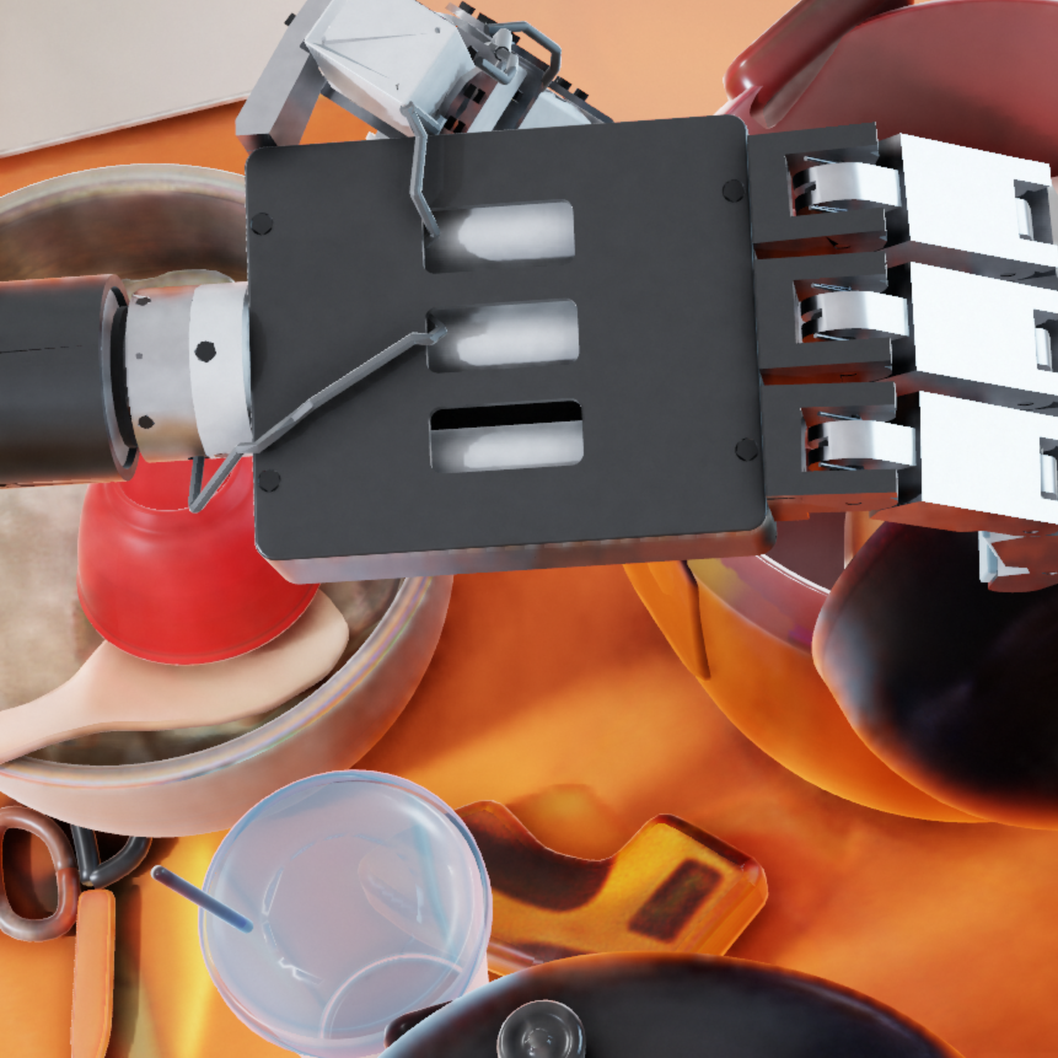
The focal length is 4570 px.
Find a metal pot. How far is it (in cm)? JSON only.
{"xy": [404, 628], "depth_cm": 159.7}
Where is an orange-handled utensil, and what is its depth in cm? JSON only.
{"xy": [92, 949], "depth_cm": 168.2}
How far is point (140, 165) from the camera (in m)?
1.68
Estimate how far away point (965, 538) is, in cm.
126.6
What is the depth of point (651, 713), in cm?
170.8
